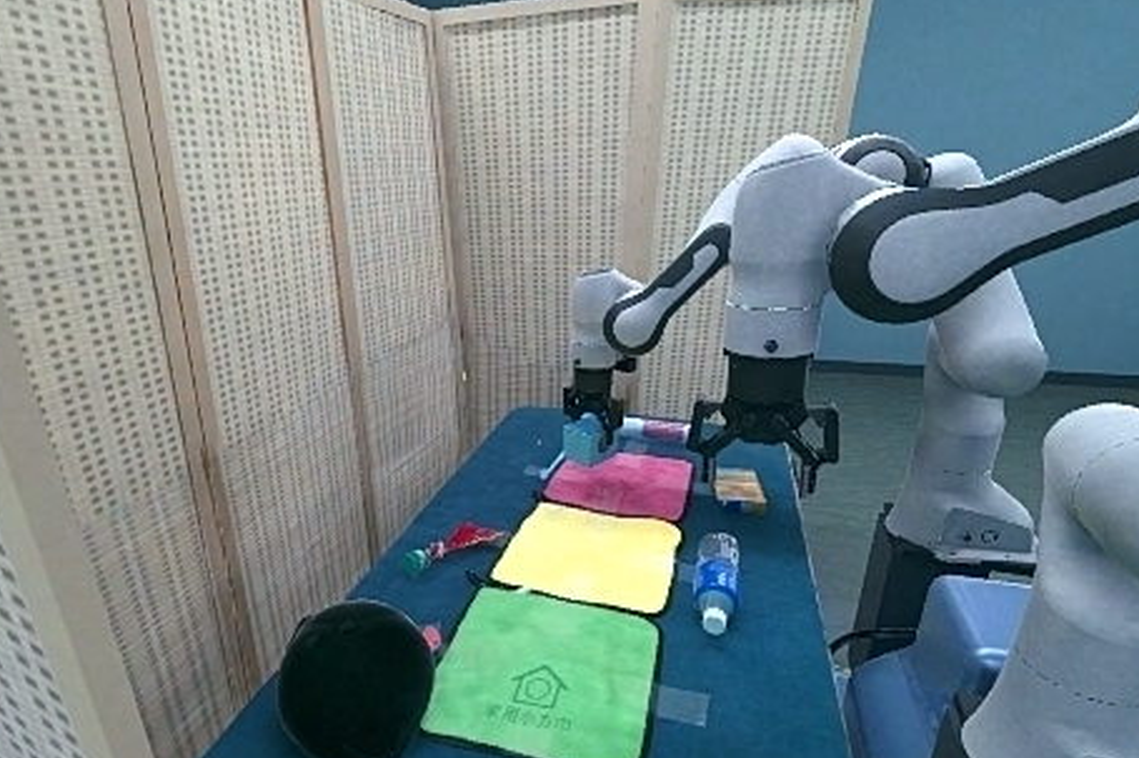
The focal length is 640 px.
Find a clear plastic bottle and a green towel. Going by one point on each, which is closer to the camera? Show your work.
Clear plastic bottle: at (714, 559), depth: about 97.9 cm
Green towel: at (584, 714), depth: about 78.0 cm
Depths: 78.0 < 97.9
Closer to the camera: green towel
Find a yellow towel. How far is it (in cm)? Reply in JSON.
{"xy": [639, 581], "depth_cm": 102.3}
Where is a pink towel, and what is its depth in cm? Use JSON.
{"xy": [607, 489], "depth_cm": 132.1}
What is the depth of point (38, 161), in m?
0.769
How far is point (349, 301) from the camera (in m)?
1.407
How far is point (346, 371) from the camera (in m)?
1.446
